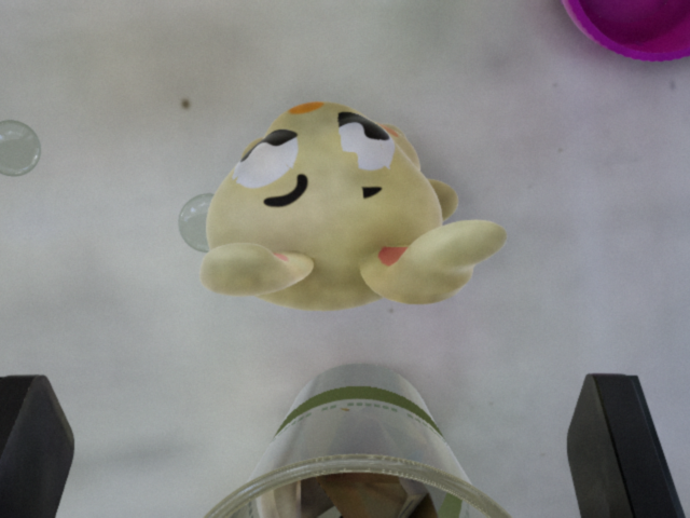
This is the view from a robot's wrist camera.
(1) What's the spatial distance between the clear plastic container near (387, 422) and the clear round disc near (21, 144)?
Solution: 6.1 in
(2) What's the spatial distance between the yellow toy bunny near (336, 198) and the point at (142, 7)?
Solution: 5.1 in
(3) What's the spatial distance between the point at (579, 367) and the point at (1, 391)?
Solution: 8.6 in
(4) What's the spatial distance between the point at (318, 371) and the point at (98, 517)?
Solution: 4.2 in
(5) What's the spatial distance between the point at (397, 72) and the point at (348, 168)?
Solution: 3.9 in
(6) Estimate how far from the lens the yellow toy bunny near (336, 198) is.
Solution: 6.8 in
